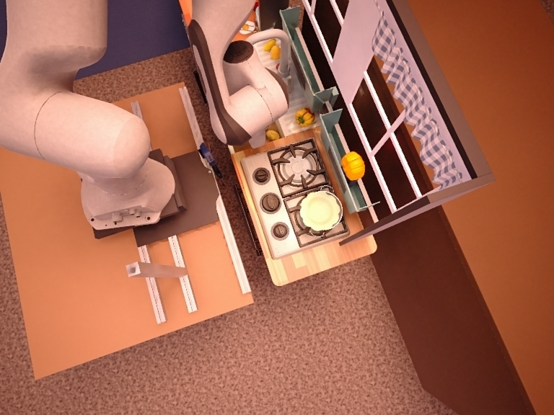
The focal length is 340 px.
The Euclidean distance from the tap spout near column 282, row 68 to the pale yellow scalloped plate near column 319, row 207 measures 39 cm.
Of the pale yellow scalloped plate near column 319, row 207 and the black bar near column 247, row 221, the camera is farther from the black bar.
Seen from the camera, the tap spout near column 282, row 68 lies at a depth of 91 cm.
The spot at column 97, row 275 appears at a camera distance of 88 cm.
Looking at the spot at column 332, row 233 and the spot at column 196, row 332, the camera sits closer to the spot at column 332, row 233.
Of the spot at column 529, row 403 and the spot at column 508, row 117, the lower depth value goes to the spot at column 529, row 403.
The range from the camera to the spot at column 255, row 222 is 92 cm.
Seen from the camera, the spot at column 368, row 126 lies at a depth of 102 cm.
